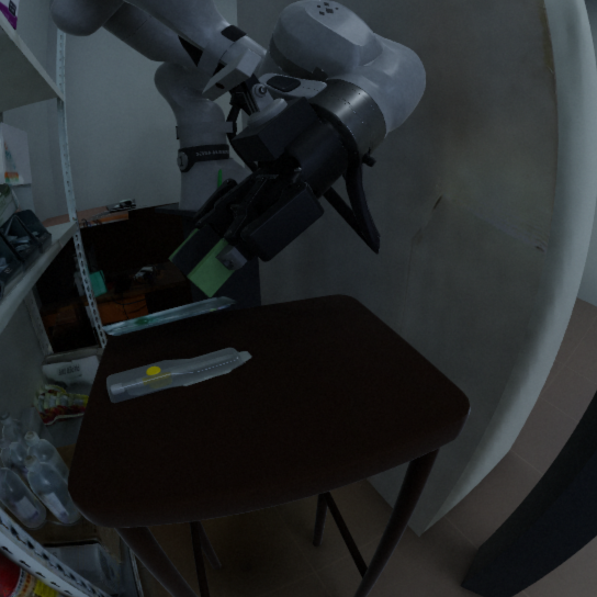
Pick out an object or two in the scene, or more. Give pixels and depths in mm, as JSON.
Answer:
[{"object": "clear bottle", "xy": [15, 498], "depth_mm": 389}, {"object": "packet", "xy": [204, 368], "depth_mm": 253}, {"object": "stool", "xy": [245, 454], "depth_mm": 183}]

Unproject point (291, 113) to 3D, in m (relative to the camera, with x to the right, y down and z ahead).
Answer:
(-0.003, -0.149, 0.232)

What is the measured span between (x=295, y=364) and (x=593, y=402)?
0.533 m

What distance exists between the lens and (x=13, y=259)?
0.430 meters

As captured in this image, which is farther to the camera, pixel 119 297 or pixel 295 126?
pixel 119 297

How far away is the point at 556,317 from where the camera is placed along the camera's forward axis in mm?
553

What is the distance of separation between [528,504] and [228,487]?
684 mm

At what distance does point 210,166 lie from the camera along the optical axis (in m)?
0.634

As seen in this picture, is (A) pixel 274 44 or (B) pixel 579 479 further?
(B) pixel 579 479

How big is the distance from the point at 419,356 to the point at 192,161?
592mm

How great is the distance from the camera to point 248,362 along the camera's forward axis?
27.4cm

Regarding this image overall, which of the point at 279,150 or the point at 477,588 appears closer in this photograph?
the point at 279,150

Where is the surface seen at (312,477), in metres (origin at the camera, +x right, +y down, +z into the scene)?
(0.010, 0.106, 0.172)

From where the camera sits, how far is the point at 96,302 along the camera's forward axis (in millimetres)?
1211

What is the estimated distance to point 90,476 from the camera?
150 millimetres

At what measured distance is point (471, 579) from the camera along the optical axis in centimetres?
48.9

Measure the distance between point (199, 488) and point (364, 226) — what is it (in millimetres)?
257

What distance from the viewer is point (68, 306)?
1.180 metres
